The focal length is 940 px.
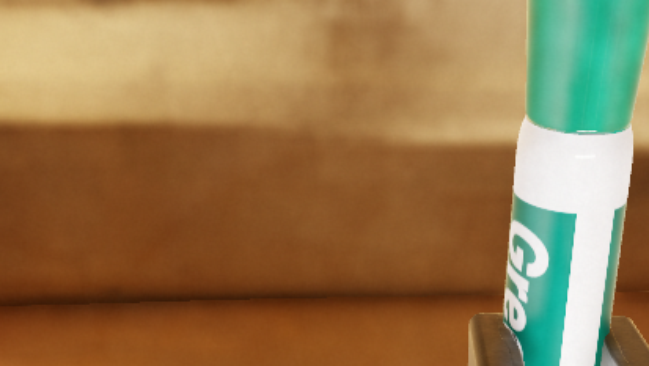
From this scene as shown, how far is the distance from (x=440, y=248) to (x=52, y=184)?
14.1cm

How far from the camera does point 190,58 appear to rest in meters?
0.295

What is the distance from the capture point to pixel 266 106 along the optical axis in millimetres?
306

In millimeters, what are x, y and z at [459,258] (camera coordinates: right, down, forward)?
(51, 29, 354)

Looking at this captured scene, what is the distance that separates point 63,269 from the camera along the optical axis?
355 millimetres

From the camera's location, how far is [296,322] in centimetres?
35.8

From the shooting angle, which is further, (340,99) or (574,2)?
(340,99)

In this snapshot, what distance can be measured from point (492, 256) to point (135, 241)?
0.437ft

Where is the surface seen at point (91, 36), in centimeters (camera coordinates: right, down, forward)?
(-7.0, -4.4, 28.9)

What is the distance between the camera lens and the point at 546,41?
135mm

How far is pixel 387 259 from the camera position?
1.161ft

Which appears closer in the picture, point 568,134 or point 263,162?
point 568,134

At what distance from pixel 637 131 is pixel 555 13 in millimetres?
196

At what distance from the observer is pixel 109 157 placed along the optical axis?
0.320m

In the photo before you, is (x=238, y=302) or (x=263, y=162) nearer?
(x=263, y=162)

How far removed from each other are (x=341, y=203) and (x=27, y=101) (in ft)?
0.361

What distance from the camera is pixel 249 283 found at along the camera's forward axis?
0.362 meters
